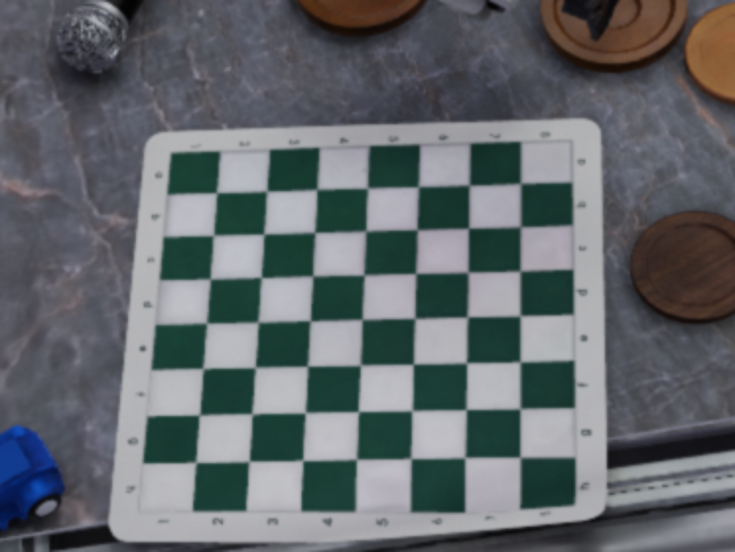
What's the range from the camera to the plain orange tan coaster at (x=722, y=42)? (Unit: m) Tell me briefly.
About 1.88 meters.
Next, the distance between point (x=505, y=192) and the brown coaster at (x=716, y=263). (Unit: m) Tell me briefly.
Around 0.16 meters.
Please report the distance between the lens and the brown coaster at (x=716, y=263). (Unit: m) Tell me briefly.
Close to 1.78 meters.
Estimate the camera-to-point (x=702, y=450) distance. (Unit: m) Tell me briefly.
Around 1.77 meters.
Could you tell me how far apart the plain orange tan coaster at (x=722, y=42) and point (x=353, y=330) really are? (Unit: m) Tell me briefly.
Around 0.36 meters.
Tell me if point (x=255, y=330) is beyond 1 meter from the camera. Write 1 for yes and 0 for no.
1
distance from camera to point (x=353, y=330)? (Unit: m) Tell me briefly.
1.78 meters.
